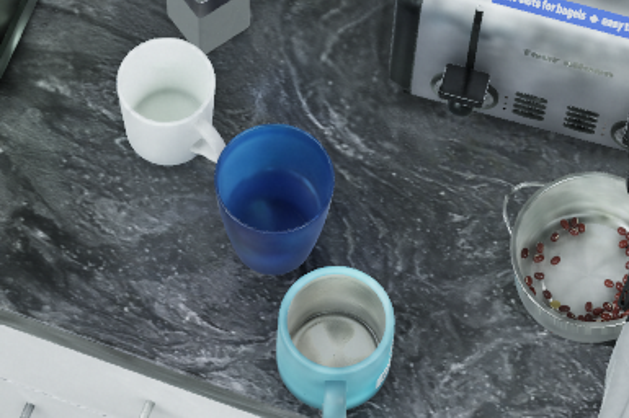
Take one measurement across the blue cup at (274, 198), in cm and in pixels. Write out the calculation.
True size ~ 8.5 cm
Edges: (214, 178), (326, 216)
Apparent size = sqrt((326 - 214)**2 + (216 - 178)**2) = 118 px
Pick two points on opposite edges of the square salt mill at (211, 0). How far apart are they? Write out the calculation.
True size ~ 6.5 cm
Edges: (166, 0), (249, 0)
Apparent size = 249 - 166 = 83 px
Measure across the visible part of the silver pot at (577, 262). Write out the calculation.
True size ~ 11.9 cm
Edges: (567, 175), (567, 339)
Apparent size = 339 - 175 = 164 px
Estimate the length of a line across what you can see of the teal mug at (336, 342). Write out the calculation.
True size ~ 8.2 cm
Edges: (277, 342), (393, 342)
Apparent size = 393 - 277 = 116 px
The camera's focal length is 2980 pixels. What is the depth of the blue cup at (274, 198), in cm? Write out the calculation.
Depth = focal length * true size / apparent size = 2980 * 8.5 / 118 = 214.7 cm
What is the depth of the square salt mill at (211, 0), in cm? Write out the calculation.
Depth = focal length * true size / apparent size = 2980 * 6.5 / 83 = 233.4 cm
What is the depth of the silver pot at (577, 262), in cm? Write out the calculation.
Depth = focal length * true size / apparent size = 2980 * 11.9 / 164 = 216.2 cm
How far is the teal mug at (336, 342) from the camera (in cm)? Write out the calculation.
Depth = focal length * true size / apparent size = 2980 * 8.2 / 116 = 210.7 cm
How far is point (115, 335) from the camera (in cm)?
218.4
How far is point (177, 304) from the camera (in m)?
2.198
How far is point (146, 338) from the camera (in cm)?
218.5
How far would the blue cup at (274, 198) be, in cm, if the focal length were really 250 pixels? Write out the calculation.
Depth = focal length * true size / apparent size = 250 * 8.5 / 118 = 18.0 cm
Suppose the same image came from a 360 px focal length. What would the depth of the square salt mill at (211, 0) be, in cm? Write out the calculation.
Depth = focal length * true size / apparent size = 360 * 6.5 / 83 = 28.2 cm
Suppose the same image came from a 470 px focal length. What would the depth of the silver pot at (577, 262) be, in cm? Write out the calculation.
Depth = focal length * true size / apparent size = 470 * 11.9 / 164 = 34.1 cm
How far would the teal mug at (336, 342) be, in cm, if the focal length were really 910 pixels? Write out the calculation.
Depth = focal length * true size / apparent size = 910 * 8.2 / 116 = 64.3 cm
